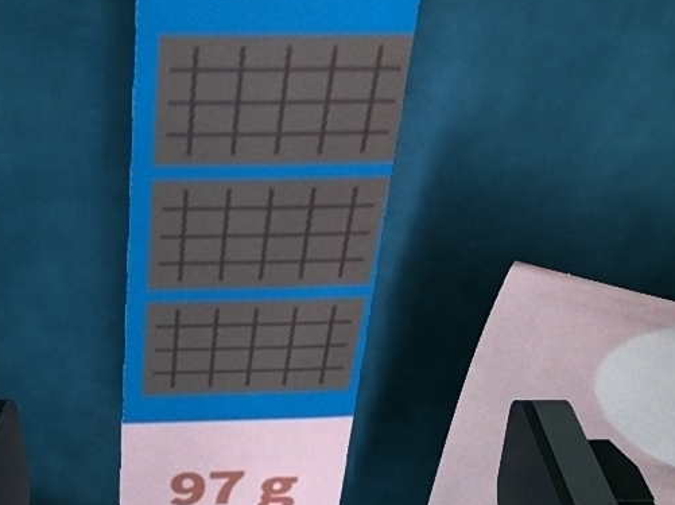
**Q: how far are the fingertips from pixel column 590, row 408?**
approx. 90 mm

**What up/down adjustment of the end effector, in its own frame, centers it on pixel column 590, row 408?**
down 35 mm

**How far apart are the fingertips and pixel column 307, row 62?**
approx. 67 mm

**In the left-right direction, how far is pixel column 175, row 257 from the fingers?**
left 17 mm

